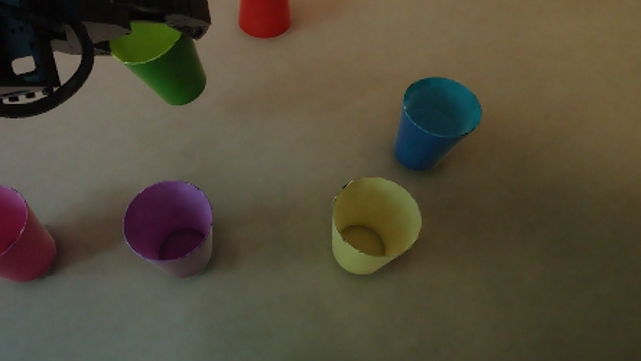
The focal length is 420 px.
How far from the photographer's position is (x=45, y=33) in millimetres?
226

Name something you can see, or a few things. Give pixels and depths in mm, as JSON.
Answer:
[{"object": "purple plastic cup", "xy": [169, 244], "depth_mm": 420}, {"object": "yellow plastic cup", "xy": [371, 208], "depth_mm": 428}, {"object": "blue plastic cup", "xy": [439, 101], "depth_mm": 482}]

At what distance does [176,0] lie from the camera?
12.00 inches

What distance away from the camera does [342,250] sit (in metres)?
0.38

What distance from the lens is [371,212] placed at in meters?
0.43

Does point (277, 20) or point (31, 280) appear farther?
point (277, 20)

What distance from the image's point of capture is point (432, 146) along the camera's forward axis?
44.2cm

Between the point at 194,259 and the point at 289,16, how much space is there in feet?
1.24

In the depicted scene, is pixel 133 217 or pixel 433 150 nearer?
pixel 133 217

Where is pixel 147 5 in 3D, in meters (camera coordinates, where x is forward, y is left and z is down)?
(0.287, 0.121, -0.123)

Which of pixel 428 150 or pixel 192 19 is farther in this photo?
pixel 428 150

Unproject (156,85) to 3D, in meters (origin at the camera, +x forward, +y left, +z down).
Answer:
(0.398, 0.160, -0.092)

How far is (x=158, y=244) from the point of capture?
41.2 centimetres

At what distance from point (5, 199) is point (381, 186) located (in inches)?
13.82

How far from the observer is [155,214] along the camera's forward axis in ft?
1.28

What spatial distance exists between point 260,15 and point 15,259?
40.3 centimetres

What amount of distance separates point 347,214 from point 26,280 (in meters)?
0.32

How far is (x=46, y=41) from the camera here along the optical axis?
226 mm
